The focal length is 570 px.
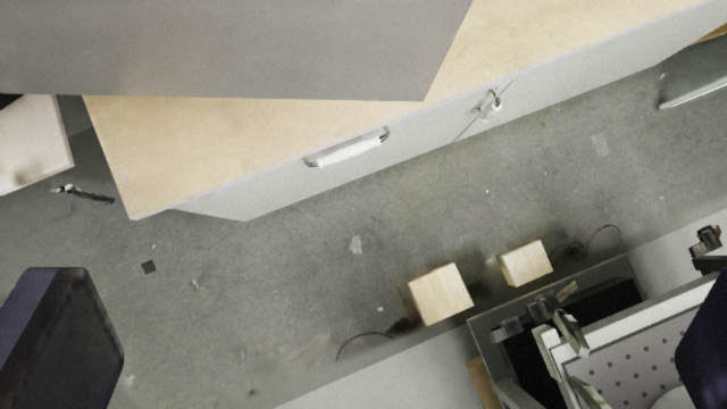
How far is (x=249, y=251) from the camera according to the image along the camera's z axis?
5.369 ft

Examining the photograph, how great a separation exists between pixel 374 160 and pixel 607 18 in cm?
62.4

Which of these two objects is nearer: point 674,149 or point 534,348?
point 534,348

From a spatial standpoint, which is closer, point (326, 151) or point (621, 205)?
point (326, 151)

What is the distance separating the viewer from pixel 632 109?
1683mm

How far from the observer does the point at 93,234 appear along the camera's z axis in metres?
1.632

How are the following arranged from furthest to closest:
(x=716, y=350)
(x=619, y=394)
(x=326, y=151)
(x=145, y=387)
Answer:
(x=145, y=387)
(x=326, y=151)
(x=619, y=394)
(x=716, y=350)

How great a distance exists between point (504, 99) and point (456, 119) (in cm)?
10.3

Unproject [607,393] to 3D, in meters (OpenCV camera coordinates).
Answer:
(0.305, 0.237, 0.719)

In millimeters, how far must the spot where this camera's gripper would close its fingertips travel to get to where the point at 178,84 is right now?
332

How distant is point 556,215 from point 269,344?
0.899 meters

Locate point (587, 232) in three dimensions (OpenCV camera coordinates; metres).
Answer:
(0.648, 0.080, 1.657)

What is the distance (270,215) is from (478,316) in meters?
0.640

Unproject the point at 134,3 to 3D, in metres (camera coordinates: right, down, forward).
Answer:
(-0.102, -0.089, 0.255)

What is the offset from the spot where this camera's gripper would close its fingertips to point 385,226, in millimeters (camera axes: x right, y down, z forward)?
(58, 57, 1556)

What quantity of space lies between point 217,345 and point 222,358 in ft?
0.122

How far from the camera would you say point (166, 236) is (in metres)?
1.635

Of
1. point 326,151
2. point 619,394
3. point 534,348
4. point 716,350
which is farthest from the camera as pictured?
point 534,348

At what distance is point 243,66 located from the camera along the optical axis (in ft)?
1.124

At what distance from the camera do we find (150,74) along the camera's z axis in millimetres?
362

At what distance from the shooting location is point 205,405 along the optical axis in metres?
1.606

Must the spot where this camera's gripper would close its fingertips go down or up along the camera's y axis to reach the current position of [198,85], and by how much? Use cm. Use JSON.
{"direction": "up", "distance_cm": 8.7}

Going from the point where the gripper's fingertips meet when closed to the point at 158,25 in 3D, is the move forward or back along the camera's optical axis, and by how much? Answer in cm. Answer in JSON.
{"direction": "forward", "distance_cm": 18.8}

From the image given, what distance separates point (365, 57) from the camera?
32.3 centimetres

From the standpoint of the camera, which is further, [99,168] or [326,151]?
[99,168]

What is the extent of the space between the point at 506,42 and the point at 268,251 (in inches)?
40.78

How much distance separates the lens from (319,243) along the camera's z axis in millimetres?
1641
